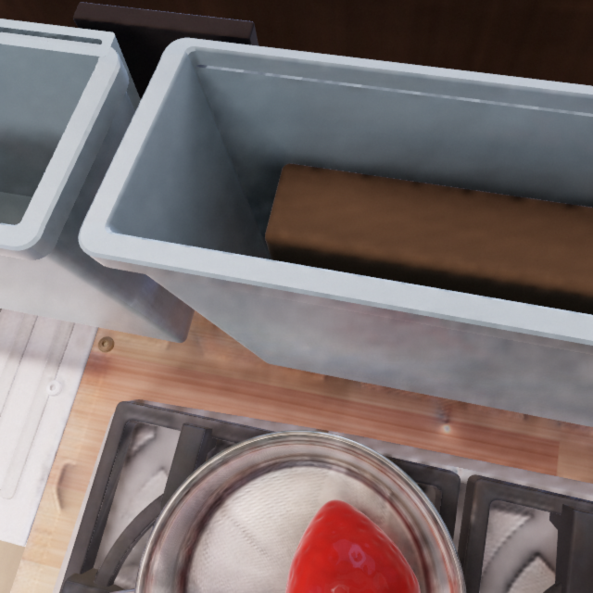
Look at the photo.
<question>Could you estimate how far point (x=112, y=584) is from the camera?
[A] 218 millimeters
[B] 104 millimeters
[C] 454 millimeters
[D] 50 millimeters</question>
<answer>[A] 218 millimeters</answer>
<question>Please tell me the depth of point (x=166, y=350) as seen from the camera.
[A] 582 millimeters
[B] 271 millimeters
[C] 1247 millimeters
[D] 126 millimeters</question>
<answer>[B] 271 millimeters</answer>
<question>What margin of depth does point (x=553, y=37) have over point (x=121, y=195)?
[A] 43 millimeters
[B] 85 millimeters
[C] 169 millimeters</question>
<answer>[C] 169 millimeters</answer>
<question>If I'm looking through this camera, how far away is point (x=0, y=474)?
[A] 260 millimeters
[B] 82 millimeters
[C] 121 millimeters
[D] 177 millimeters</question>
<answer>[A] 260 millimeters</answer>
